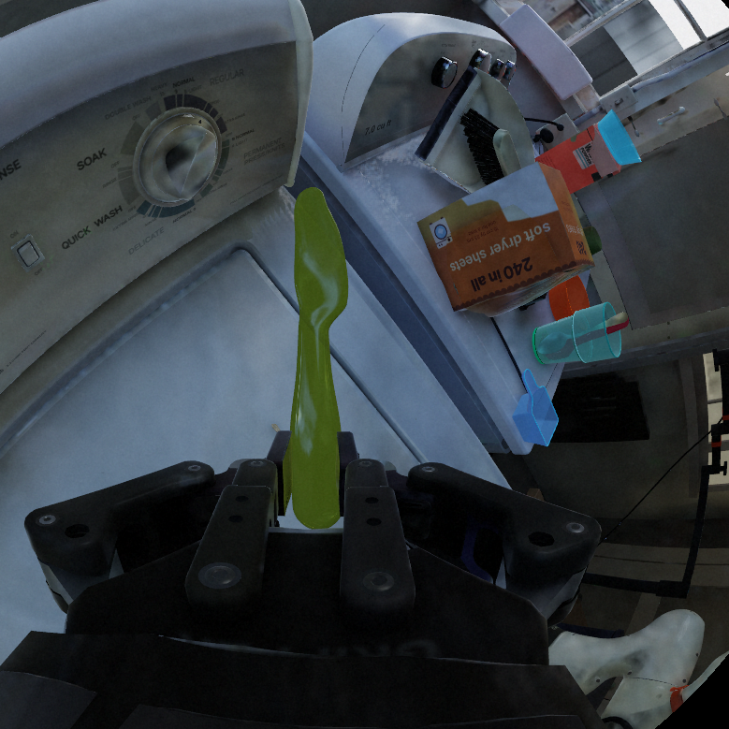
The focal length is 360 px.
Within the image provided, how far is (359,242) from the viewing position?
1.435ft

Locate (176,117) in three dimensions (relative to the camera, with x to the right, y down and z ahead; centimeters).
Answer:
(-11.6, -15.5, 16.2)

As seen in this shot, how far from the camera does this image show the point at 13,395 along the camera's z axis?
0.593 feet

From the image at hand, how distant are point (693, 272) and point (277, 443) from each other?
1374mm

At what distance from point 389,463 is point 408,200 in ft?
1.37

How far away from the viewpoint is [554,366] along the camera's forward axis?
1.951ft

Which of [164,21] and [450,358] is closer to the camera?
[164,21]

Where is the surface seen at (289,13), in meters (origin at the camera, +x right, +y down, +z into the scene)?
(-0.050, -0.271, 0.174)

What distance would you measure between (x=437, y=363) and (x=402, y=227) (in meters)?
0.20

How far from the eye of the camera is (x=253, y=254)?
32.0 centimetres

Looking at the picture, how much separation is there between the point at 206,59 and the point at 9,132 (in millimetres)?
134

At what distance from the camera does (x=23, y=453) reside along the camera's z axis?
0.600 feet

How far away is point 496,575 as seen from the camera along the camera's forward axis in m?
0.08

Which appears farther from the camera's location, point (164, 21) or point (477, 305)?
point (477, 305)

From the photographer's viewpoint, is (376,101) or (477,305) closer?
(376,101)

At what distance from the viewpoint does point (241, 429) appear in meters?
0.29

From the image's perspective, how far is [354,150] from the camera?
0.37m
